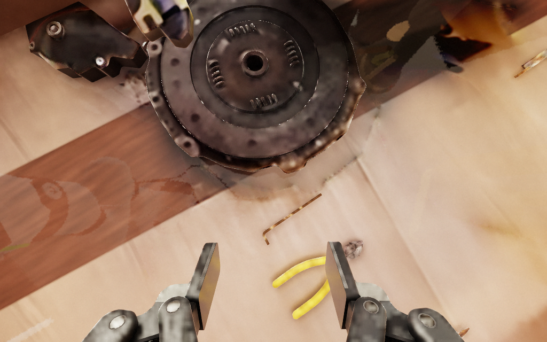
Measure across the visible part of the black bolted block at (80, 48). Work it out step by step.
Real size ≈ 8.4 cm
Opposite edges: (64, 73), (102, 18)
Apparent size = √((102 − 64)² + (73 − 18)²) = 67 px
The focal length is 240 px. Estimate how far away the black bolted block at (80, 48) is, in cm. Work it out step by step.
Depth = focal length × real size ÷ apparent size = 240 × 8.4 ÷ 67 = 30.1 cm
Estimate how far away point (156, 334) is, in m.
0.090
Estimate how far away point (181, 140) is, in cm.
27.4
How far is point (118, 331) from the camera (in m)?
0.086
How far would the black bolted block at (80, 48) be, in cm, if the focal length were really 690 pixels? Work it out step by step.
Depth = focal length × real size ÷ apparent size = 690 × 8.4 ÷ 67 = 86.5 cm
